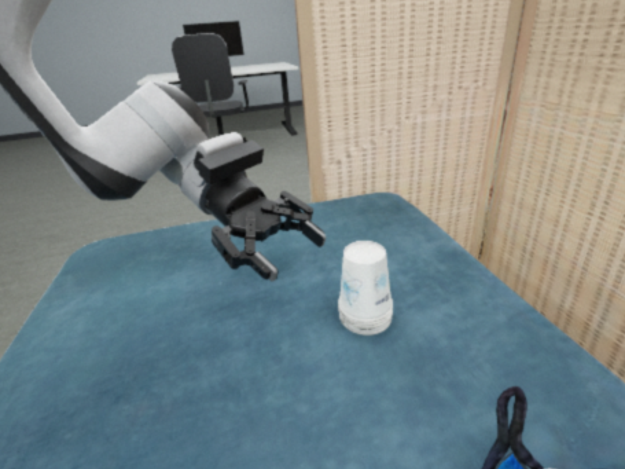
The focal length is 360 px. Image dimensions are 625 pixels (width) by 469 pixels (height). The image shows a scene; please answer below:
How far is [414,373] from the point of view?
421 mm

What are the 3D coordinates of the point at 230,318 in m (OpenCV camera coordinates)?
(-0.115, 0.115, 0.520)

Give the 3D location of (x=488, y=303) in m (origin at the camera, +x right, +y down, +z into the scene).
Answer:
(0.243, 0.092, 0.505)

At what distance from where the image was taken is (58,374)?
45.9cm

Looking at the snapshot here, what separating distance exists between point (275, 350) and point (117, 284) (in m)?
0.317

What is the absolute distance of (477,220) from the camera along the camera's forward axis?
99.8 cm

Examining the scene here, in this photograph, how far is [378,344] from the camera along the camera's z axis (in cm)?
46.0

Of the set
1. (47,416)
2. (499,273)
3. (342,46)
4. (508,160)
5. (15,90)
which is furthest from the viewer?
(499,273)

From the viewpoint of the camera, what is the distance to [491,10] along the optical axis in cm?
73.9

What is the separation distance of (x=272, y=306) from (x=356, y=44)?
1.803ft

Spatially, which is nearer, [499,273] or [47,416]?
[47,416]

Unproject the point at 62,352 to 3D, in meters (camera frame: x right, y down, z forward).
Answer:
(-0.325, 0.151, 0.489)

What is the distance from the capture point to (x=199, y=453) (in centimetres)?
36.6

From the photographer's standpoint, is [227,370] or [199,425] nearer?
[199,425]

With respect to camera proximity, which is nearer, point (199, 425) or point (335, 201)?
point (199, 425)

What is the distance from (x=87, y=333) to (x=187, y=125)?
12.49 inches

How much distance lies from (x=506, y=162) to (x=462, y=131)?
14.3 centimetres

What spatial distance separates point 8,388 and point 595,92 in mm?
1015

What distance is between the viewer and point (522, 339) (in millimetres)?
449

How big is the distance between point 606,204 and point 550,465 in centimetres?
56.5

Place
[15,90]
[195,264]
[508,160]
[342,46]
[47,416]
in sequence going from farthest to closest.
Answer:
[508,160] > [342,46] > [195,264] > [47,416] > [15,90]

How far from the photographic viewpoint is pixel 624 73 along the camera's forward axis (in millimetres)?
599

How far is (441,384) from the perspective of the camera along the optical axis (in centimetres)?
40.7
